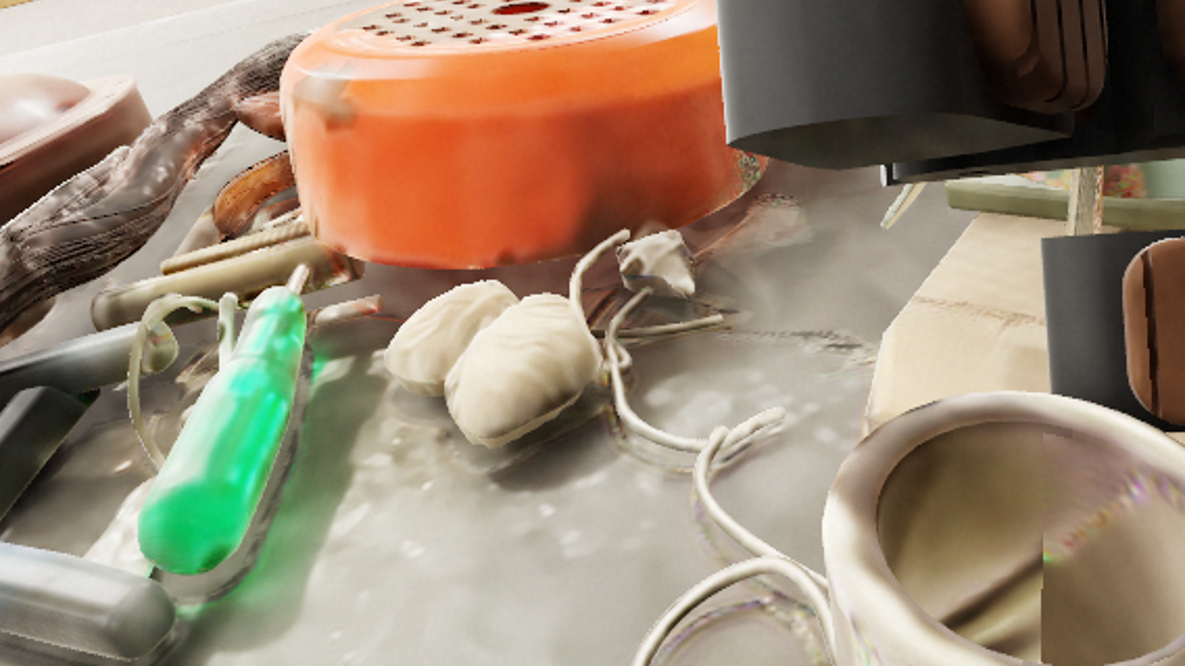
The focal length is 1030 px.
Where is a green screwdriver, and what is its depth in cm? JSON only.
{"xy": [207, 518], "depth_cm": 20.6}
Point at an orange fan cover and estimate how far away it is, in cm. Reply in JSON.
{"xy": [464, 140], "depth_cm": 26.0}
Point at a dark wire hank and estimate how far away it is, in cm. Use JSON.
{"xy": [19, 264], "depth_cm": 27.8}
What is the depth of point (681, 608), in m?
0.175
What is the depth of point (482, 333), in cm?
23.5
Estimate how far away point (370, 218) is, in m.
0.278
